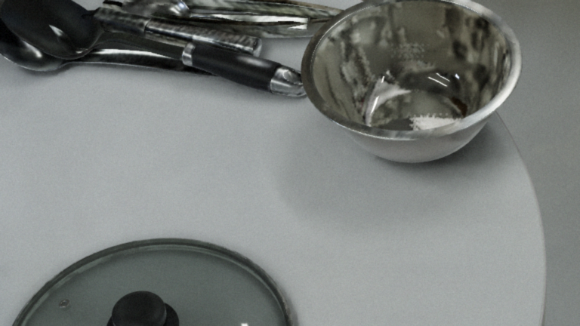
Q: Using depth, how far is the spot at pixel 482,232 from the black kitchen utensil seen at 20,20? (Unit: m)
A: 0.54
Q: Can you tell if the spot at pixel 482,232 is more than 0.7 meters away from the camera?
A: Yes.
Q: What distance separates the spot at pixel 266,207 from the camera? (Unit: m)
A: 1.58
